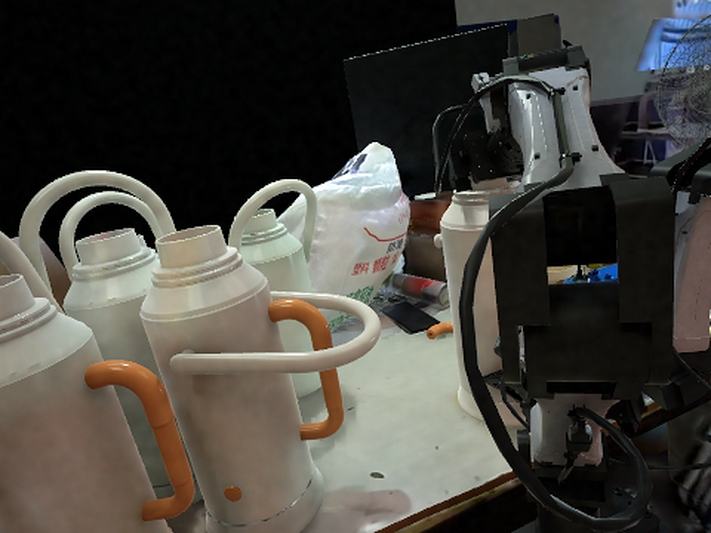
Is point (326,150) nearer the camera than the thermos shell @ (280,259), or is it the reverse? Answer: The thermos shell @ (280,259).
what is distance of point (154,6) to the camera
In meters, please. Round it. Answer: Roughly 1.7 m.
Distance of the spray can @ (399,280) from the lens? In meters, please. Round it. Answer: Roughly 1.3 m.
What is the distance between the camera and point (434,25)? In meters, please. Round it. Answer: Roughly 2.1 m.
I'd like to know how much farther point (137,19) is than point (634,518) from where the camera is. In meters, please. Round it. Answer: Roughly 1.5 m.
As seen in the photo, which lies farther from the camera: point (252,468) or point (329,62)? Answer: Point (329,62).
